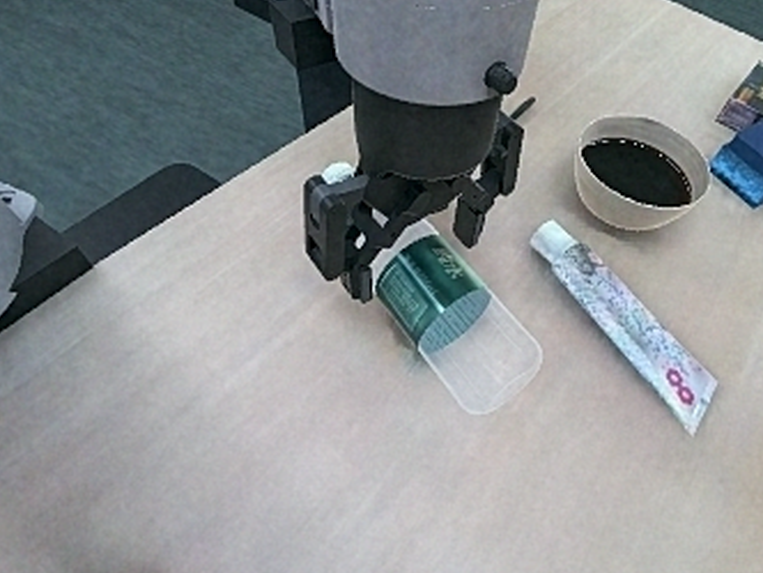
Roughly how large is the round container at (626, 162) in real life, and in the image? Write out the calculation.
True size ≈ 12.0 cm
Opposite edges: (575, 172), (709, 172)
Size in pixels = 709 - 575 = 134 px
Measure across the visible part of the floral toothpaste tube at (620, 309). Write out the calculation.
True size ≈ 15.2 cm
Opposite edges: (569, 248), (705, 410)
Size in pixels = √((705 - 569)² + (410 - 248)²) = 212 px
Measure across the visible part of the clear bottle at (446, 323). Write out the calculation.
True size ≈ 6.0 cm
Opposite edges: (418, 349), (486, 288)
Size in pixels = √((486 - 418)² + (349 - 288)²) = 91 px
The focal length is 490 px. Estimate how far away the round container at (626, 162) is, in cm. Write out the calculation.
Depth = focal length · true size / size in pixels = 490 · 12.0 / 134 = 43.9 cm
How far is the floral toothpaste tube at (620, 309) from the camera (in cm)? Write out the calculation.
Depth = focal length · true size / size in pixels = 490 · 15.2 / 212 = 35.1 cm
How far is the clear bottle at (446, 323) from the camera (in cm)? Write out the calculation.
Depth = focal length · true size / size in pixels = 490 · 6.0 / 91 = 32.3 cm
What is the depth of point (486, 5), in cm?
17.7
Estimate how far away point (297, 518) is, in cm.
28.9
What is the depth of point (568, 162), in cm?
49.8
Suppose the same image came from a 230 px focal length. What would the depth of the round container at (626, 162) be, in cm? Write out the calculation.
Depth = focal length · true size / size in pixels = 230 · 12.0 / 134 = 20.6 cm
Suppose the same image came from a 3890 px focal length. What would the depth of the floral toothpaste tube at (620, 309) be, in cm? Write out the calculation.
Depth = focal length · true size / size in pixels = 3890 · 15.2 / 212 = 278.9 cm
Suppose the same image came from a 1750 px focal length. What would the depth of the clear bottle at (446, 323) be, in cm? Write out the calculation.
Depth = focal length · true size / size in pixels = 1750 · 6.0 / 91 = 115.4 cm
